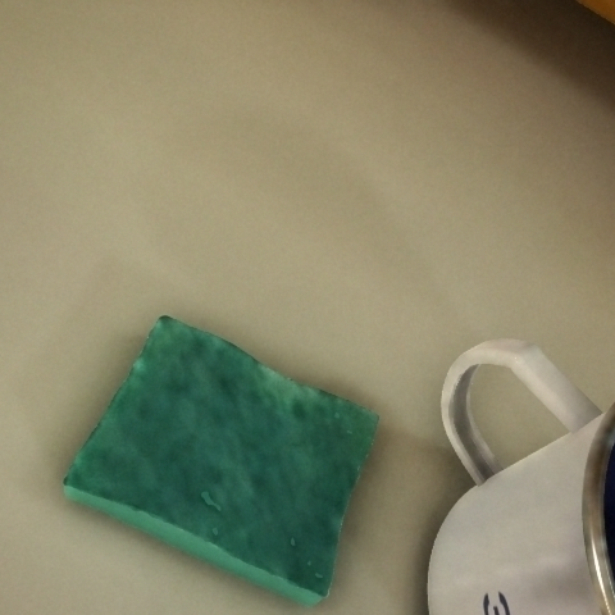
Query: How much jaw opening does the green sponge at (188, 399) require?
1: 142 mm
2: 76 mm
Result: 2: 76 mm
